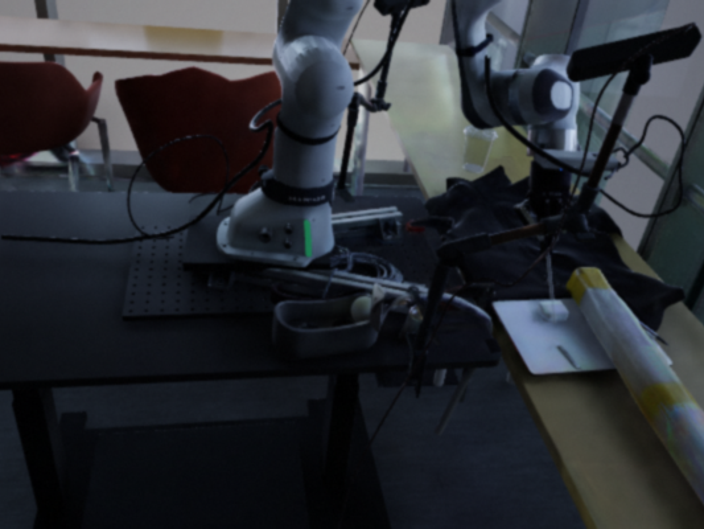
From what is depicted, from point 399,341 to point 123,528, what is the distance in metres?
0.753

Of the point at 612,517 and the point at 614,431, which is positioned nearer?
the point at 612,517

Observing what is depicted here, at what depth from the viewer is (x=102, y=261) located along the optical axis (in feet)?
4.158

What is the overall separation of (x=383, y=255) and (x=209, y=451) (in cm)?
66.6

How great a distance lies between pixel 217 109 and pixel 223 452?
3.874 ft

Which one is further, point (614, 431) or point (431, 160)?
point (431, 160)

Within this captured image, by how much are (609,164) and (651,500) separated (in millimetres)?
544

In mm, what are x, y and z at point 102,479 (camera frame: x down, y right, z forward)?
(486, -565, 1508)

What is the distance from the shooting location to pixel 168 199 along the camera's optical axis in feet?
4.898

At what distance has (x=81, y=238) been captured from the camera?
1324 millimetres

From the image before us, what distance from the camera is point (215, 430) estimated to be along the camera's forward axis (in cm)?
166.0

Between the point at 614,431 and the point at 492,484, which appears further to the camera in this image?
the point at 492,484

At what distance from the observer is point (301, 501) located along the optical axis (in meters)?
1.510

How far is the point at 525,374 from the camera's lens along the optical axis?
3.885 feet

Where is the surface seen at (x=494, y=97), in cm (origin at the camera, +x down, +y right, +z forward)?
(-28.7, 24.5, 112.8)

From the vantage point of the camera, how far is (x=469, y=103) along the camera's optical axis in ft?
3.817

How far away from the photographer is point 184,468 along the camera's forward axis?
1554 mm
